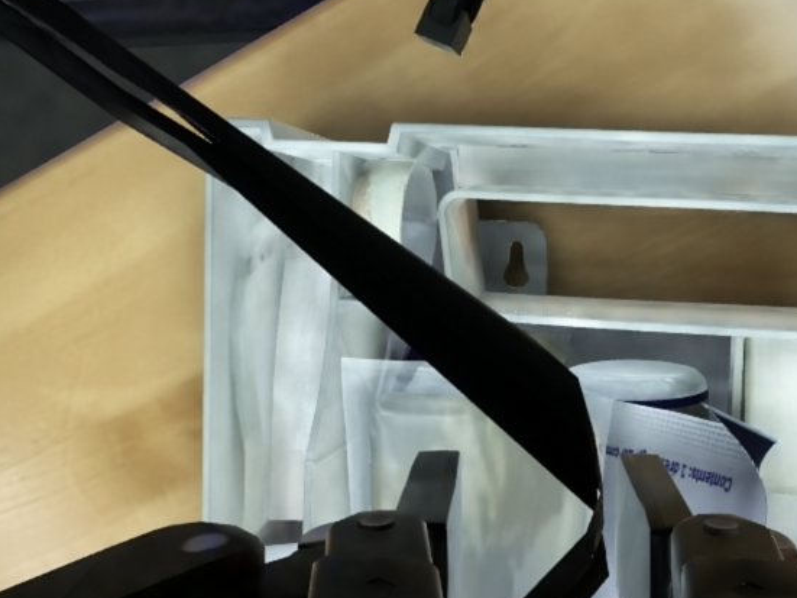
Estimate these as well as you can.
> What's the distance between the gripper's fingertips and point (7, 488)?
A: 201 mm
B: 127 mm
C: 507 mm
D: 320 mm
A
> How big is the gap between the gripper tips and point (23, 407)?
A: 96 mm
B: 193 mm
B
